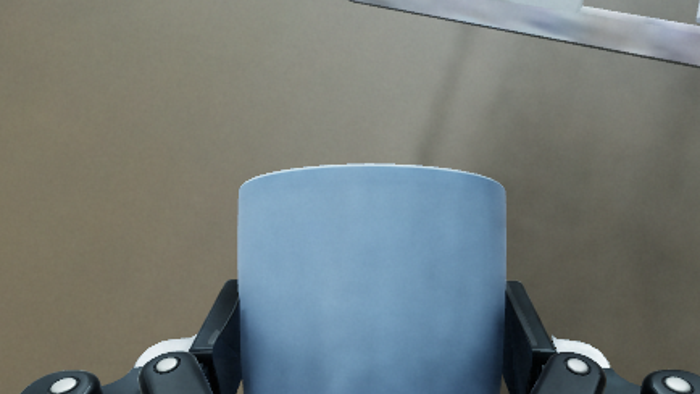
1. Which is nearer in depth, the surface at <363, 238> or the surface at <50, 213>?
The surface at <363, 238>.
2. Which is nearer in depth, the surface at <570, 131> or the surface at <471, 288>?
The surface at <471, 288>.
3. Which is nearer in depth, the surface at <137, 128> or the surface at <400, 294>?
The surface at <400, 294>.
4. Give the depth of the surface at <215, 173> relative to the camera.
The camera is 27.3 centimetres from the surface at <215, 173>.
